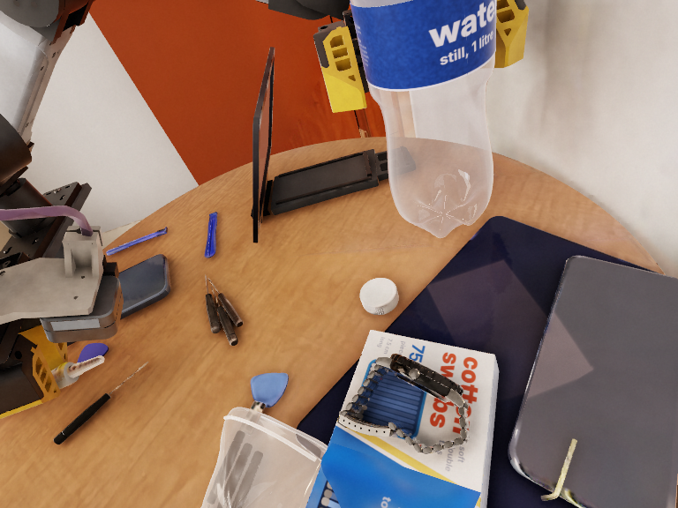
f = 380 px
camera range to the screen magnifier at (320, 183) = 17.5 inches.
the small black handled screwdriver at (80, 422) rearward offset from the clear water bottle at (423, 110) = 2.2 inches.
spatial distance the spot at pixel (550, 180) to the wristwatch at (436, 382) = 10.3 inches.
camera proximity the spot at pixel (13, 273) vs the wristwatch at (436, 382) = The wristwatch at (436, 382).
